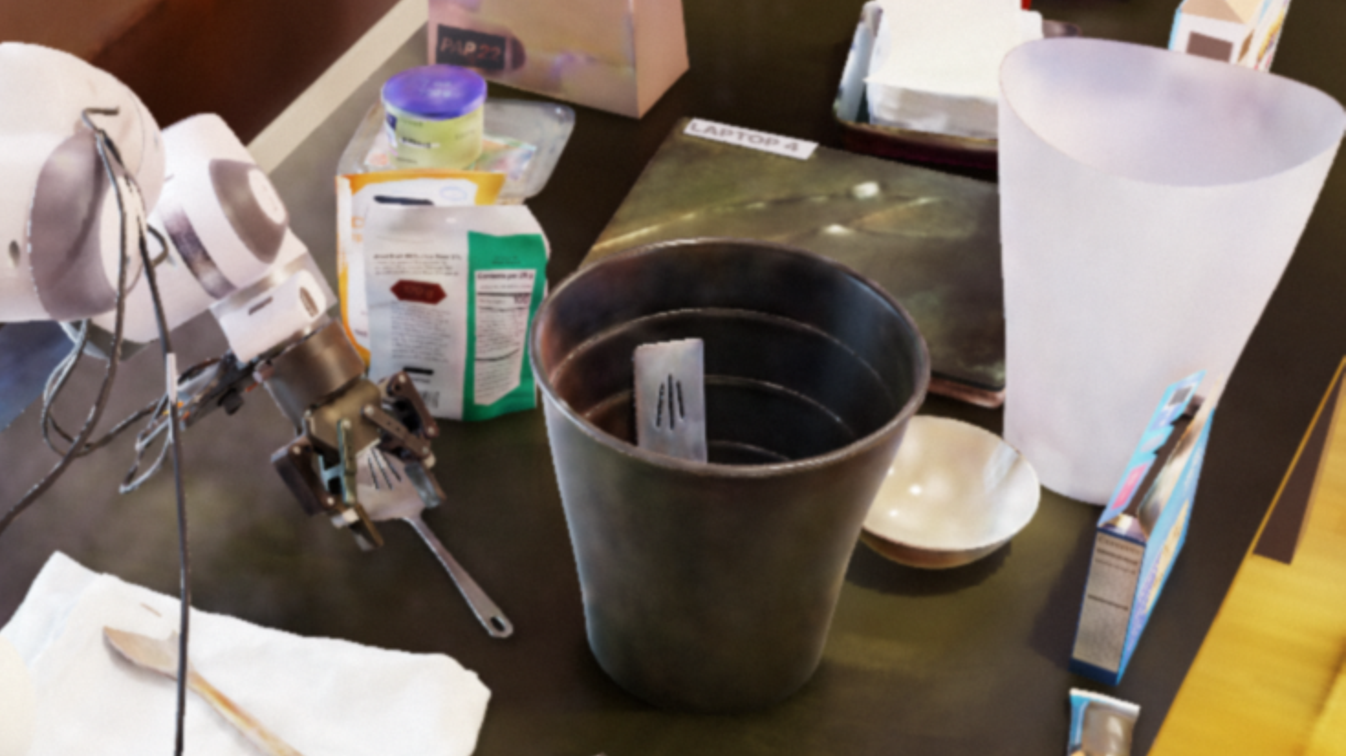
> How wide does the black bucket seen at (713, 599) measure in feet? Return JSON.
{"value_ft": 0.8}
> depth of the black bucket seen at (713, 599)
Report lengths in feet. Return JSON.
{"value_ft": 6.6}
